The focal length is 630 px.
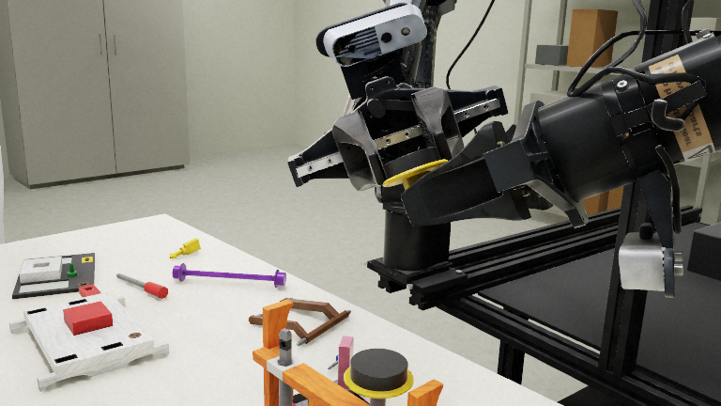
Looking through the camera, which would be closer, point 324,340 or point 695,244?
point 324,340

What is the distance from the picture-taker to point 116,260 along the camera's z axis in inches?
40.09

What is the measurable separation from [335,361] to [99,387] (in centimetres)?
25.5

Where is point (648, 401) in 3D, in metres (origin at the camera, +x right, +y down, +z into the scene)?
(0.323, 0.223, 0.706)

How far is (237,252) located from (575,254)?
1.919 feet

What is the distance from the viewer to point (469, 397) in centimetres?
66.6

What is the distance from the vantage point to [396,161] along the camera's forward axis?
0.38m

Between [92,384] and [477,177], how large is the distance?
20.24 inches

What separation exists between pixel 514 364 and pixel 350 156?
70.4cm

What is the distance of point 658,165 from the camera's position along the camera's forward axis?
0.32 m

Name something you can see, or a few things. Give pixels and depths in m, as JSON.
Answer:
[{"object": "white slab", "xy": [68, 329], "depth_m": 0.735}, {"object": "purple rod", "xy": [181, 271], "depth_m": 0.932}, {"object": "red-handled rod", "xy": [149, 288], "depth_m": 0.884}]

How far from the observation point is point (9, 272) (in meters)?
0.96

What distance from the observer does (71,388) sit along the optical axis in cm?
66.1

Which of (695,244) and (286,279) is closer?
(286,279)

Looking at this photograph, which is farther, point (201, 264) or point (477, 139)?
point (201, 264)

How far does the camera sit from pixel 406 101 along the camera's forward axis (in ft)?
1.50

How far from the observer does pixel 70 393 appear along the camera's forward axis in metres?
0.65

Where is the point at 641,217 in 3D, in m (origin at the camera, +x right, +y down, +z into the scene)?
(0.301, 0.016, 0.674)
